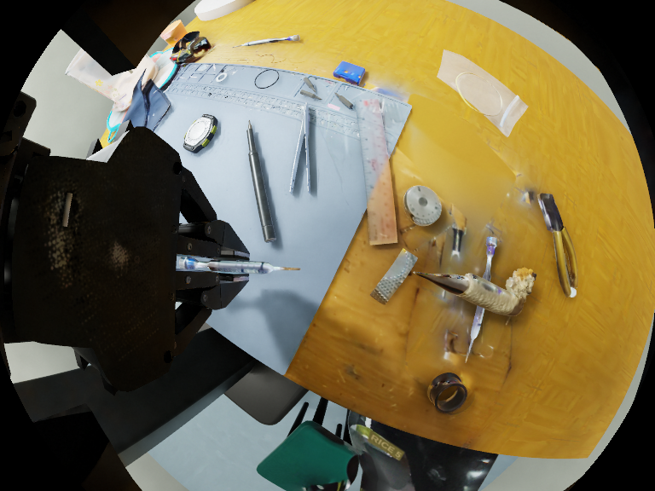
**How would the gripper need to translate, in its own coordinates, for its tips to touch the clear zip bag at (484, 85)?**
25.0 centimeters to the right, 20.1 centimeters up and 3.3 centimeters forward, gripper frame.

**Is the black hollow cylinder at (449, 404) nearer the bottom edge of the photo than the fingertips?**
Yes.

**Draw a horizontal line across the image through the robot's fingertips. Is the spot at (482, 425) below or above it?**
In the image, the spot at (482, 425) is below the robot's fingertips.

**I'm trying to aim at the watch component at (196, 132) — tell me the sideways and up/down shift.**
Translate 8.0 centimeters to the left and 14.6 centimeters up.

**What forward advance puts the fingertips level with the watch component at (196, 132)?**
2.2 centimeters or so.

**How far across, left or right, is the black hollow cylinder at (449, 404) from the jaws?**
17.6 centimeters to the right.

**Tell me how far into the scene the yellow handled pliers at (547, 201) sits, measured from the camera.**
Around 15.8 centimeters.

